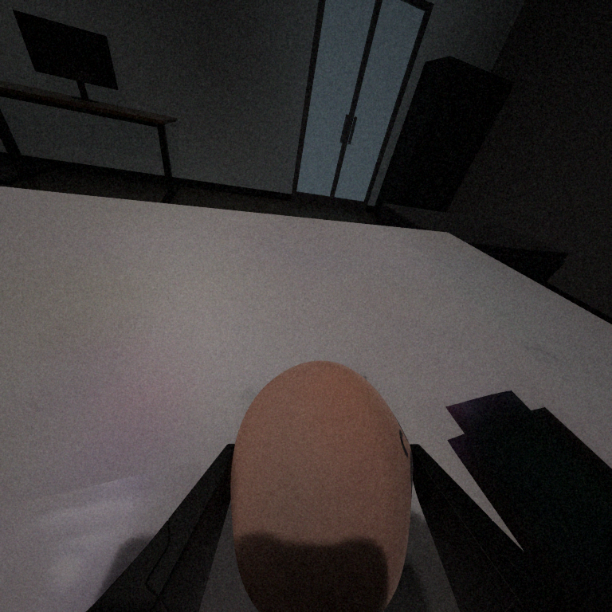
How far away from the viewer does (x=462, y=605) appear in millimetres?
78

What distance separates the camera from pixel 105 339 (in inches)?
8.83

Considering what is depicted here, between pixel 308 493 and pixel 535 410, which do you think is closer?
pixel 308 493

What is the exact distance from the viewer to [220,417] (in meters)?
0.189

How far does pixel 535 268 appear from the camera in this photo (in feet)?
3.829

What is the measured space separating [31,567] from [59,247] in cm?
36.1

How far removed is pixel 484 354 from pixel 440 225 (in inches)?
39.69

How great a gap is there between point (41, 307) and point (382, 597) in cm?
34.9

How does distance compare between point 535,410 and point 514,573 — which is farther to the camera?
point 535,410

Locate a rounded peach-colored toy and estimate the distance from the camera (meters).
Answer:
[299, 477], 0.076 meters

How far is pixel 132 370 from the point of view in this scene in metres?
0.205

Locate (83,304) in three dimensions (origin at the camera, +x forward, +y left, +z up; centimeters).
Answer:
(25.4, 24.1, 0.2)

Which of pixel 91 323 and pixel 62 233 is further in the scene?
pixel 62 233

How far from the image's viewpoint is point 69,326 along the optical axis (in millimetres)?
228

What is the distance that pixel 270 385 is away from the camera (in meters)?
0.114

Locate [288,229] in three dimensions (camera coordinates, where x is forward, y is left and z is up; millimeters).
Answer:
(541, 40, 176)

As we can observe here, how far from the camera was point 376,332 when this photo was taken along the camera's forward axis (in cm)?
30.9

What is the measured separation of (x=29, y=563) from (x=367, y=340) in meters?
0.291
